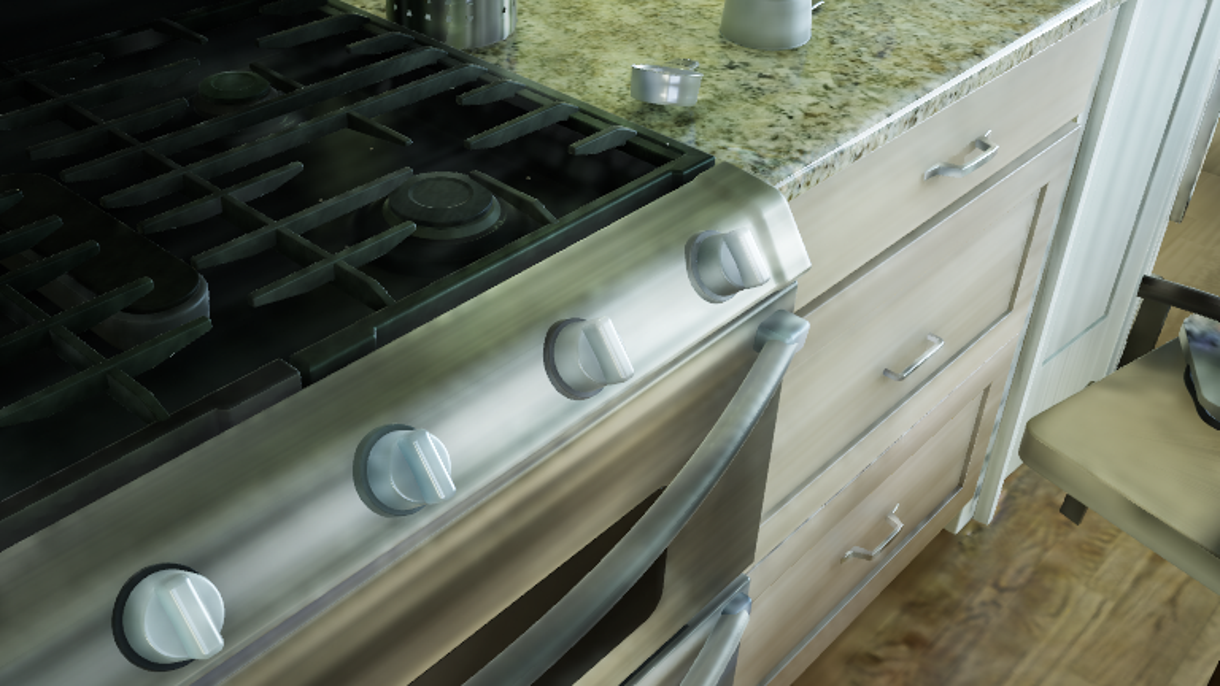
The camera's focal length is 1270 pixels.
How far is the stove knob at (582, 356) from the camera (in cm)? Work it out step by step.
Real span ≈ 4.2 cm
Edges: (556, 364), (624, 345)
Span in the image = √((624 - 556)² + (364 - 345)²) = 71 px
Distance = focal length × real span / span in the image = 1270 × 4.2 / 71 = 75.1 cm
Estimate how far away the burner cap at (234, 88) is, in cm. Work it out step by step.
Real span ≈ 5.6 cm
Edges: (198, 88), (269, 88)
Span in the image = 269 - 198 = 71 px
Distance = focal length × real span / span in the image = 1270 × 5.6 / 71 = 100.2 cm
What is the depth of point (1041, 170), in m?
1.47
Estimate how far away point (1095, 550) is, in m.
1.96
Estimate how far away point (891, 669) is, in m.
1.75
